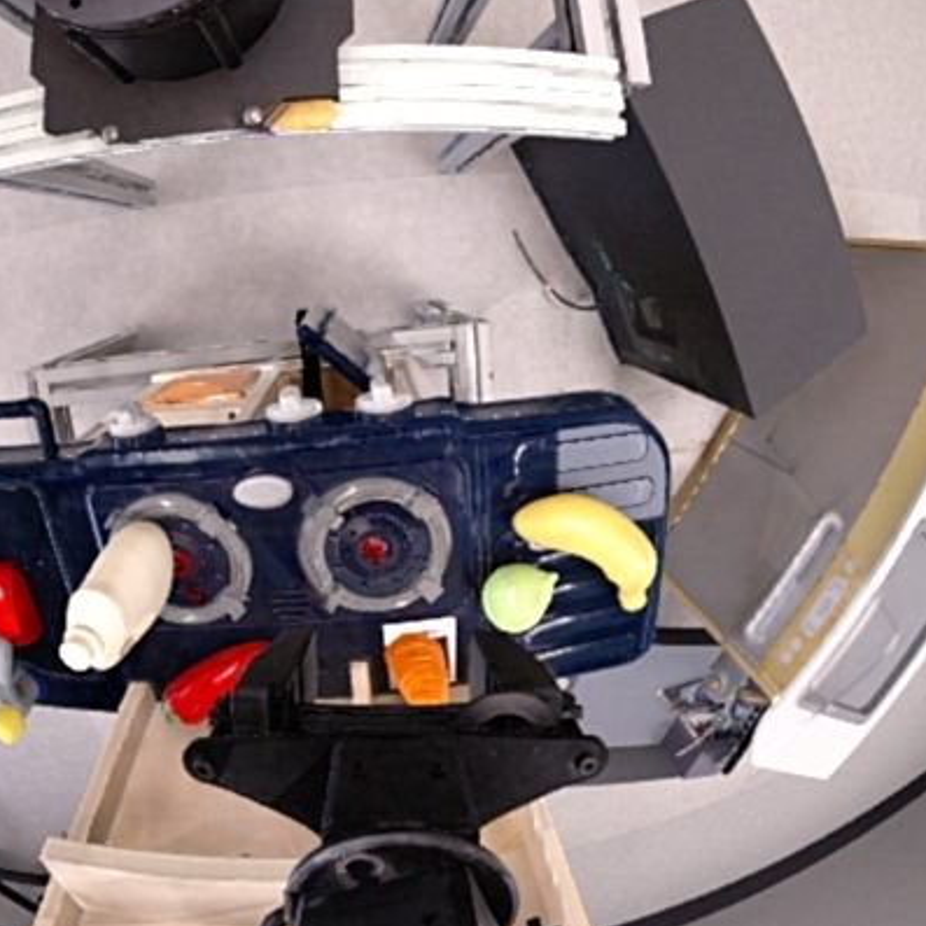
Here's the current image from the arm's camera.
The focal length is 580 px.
the grey faucet lateral side relative to the gripper: Left
lateral correction for the red round toy: 24.3 centimeters to the left
TCP line-up move for the orange carrot: 2.0 centimeters to the right and 5.8 centimeters down
the grey faucet camera distance: 28.6 centimeters
